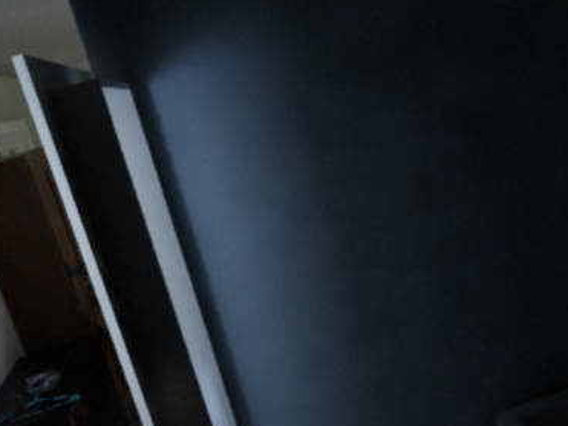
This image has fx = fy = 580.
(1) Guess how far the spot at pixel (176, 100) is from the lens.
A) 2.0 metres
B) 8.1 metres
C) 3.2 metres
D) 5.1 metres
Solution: A)
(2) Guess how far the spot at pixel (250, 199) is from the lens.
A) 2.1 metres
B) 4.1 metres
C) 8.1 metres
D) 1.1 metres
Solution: A)
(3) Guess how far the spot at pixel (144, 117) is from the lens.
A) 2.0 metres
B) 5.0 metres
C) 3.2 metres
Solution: A)
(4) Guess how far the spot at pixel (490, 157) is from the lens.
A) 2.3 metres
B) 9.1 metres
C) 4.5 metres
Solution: A)
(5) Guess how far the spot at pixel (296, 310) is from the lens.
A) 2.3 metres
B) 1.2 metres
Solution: A)
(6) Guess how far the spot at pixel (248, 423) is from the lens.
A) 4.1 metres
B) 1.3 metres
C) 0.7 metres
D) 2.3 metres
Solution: D)
